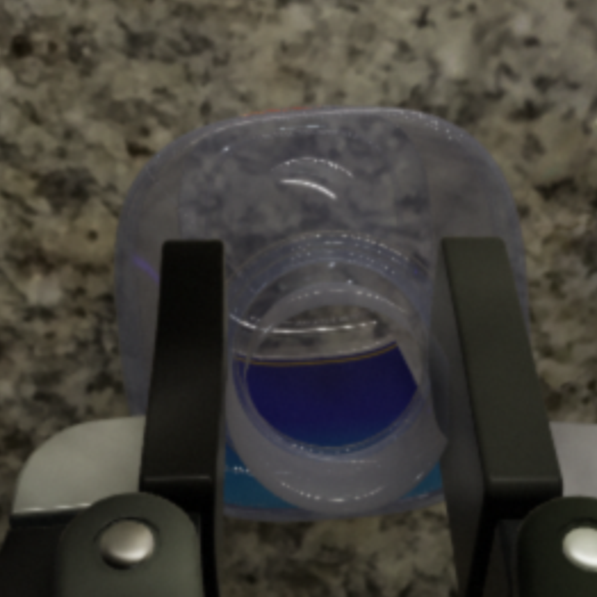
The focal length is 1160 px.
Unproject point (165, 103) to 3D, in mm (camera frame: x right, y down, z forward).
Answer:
(-40, -58, 340)

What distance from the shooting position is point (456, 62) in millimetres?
341

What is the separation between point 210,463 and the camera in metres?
0.11

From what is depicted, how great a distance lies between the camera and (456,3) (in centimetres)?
33.8

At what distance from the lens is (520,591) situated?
0.10m

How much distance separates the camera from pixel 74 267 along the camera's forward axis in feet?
1.14

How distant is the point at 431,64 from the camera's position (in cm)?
34.1

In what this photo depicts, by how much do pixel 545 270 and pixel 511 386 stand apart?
0.797ft

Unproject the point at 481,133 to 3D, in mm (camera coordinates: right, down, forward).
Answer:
(55, -50, 344)

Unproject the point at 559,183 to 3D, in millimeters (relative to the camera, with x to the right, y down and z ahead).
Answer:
(78, -35, 348)

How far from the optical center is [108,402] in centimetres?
35.4

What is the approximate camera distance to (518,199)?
348 millimetres

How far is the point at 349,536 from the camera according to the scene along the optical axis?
0.36 meters
